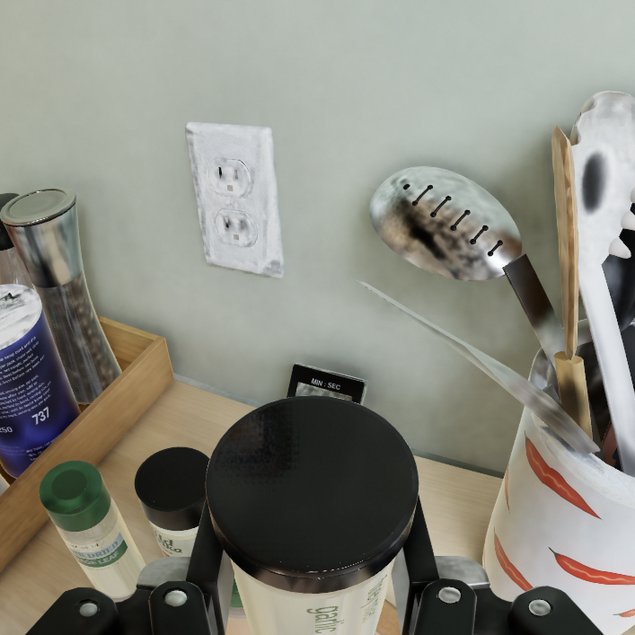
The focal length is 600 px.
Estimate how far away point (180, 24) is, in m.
0.363
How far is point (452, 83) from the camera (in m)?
0.312
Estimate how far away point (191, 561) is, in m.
0.124
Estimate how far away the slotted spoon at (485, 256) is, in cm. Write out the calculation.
Physical size ≈ 11.5 cm
Endpoints: (386, 179), (553, 308)
Apparent size = √((553 - 386)² + (308 - 179)²) = 211 px
Depth = focal length × physical size / apparent size = 600 × 11.5 / 211 = 32.7 cm
